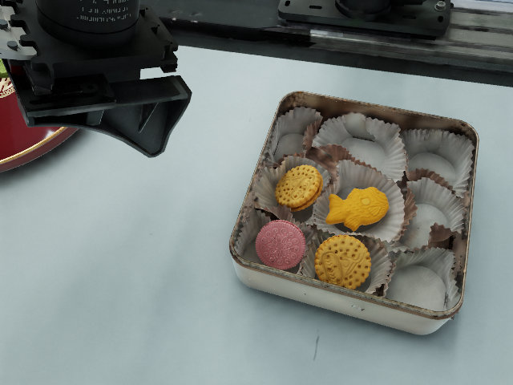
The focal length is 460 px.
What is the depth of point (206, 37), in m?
0.598
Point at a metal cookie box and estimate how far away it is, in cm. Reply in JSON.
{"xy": [397, 314], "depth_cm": 35.1}
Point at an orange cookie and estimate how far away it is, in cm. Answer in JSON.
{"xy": [339, 252], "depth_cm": 38.9}
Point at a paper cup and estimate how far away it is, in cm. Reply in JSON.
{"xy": [438, 163], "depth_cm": 46.0}
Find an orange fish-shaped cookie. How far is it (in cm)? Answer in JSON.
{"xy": [357, 204], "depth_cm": 41.9}
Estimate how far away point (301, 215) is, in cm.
44.3
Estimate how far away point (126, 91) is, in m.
0.283
